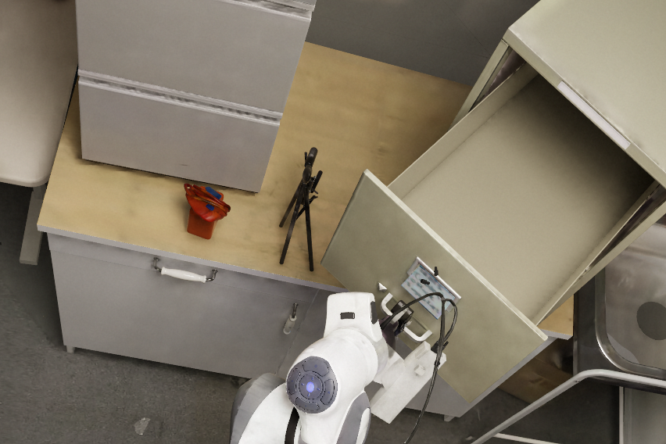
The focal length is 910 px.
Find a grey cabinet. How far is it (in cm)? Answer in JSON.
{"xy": [195, 318], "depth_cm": 234.8}
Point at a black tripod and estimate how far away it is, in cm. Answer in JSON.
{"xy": [302, 196], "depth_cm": 191.7}
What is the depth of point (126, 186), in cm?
198.6
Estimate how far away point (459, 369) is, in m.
1.484
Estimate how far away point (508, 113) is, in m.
1.771
